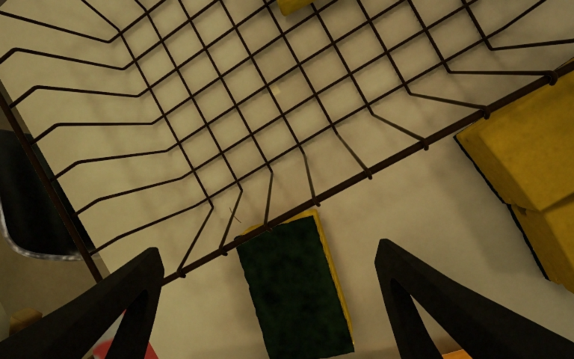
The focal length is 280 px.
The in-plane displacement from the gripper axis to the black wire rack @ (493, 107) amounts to 11 centimeters right and 4 centimeters up.
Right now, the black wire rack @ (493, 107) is 13 centimeters from the gripper tips.
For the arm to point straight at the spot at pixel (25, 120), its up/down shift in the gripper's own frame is 1 centimeter down.
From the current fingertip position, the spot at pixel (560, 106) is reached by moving 18 centimeters right, 3 centimeters up and 8 centimeters forward.
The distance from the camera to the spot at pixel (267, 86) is 23 centimeters.
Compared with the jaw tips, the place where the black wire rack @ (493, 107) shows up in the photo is higher.
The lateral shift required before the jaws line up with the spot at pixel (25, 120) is 24 centimeters left.
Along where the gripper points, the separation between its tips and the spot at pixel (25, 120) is 21 centimeters.
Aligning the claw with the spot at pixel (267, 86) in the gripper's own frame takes 0 centimeters left and 3 centimeters up.
